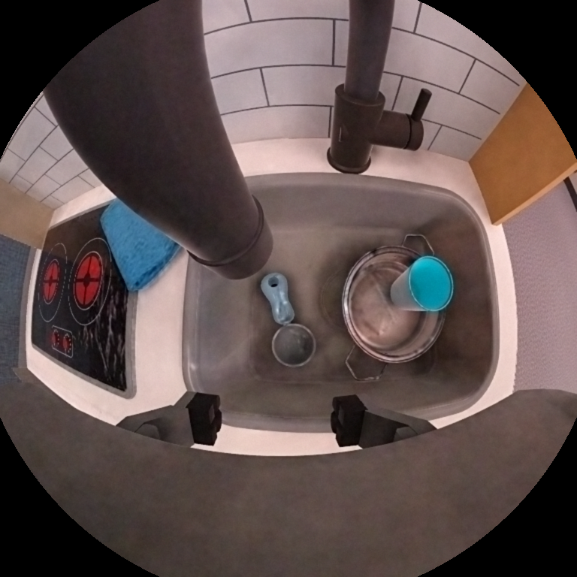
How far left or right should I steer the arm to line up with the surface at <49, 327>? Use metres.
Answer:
Left 0.299 m
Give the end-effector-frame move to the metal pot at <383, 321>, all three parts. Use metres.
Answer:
Right 0.100 m, up 0.025 m, forward 0.097 m
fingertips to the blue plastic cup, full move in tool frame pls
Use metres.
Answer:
Right 0.134 m, up 0.053 m, forward 0.092 m
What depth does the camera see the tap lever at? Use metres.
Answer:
0.101 m
